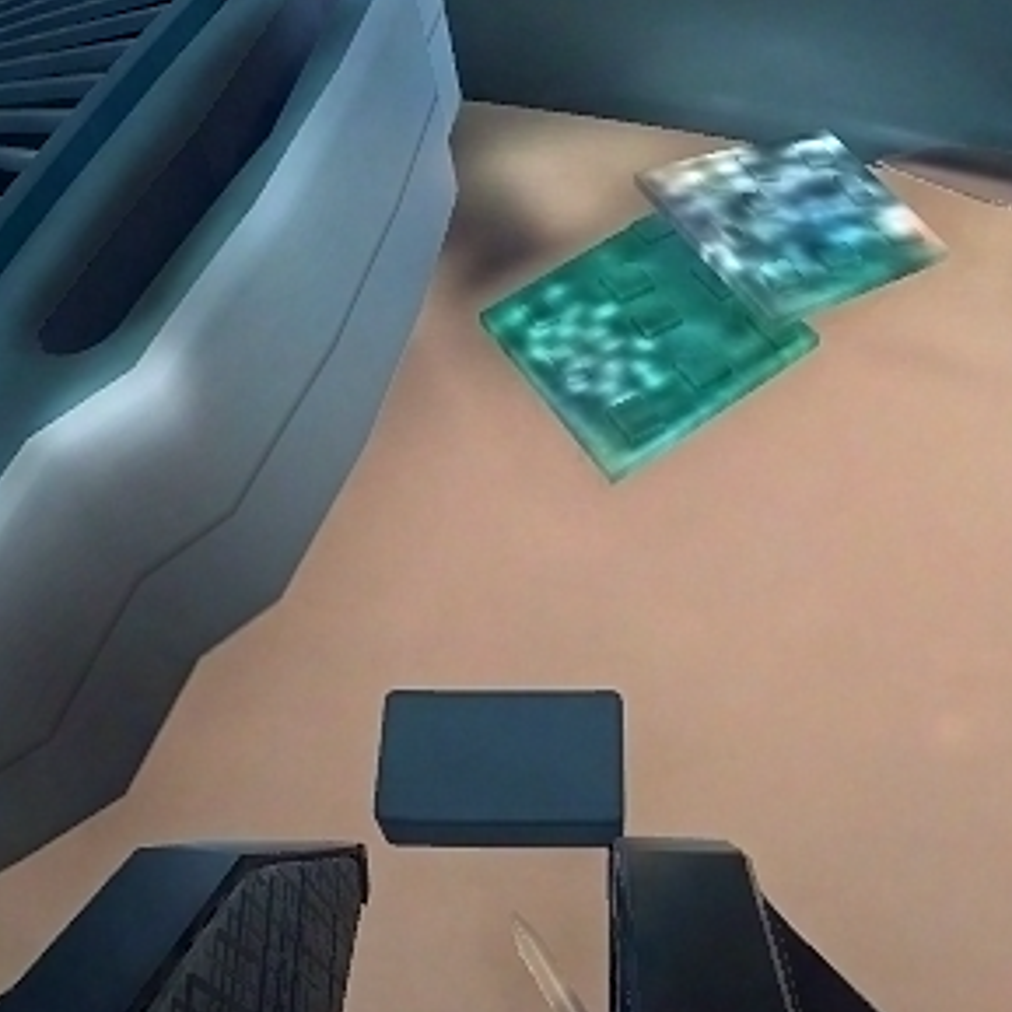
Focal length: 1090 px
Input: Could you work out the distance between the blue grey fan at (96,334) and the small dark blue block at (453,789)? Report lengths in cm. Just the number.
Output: 6.9
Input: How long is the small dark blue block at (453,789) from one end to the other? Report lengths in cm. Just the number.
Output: 2.0
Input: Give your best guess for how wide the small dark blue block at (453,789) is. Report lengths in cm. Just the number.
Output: 1.3
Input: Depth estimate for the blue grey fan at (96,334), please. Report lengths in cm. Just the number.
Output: 11.5
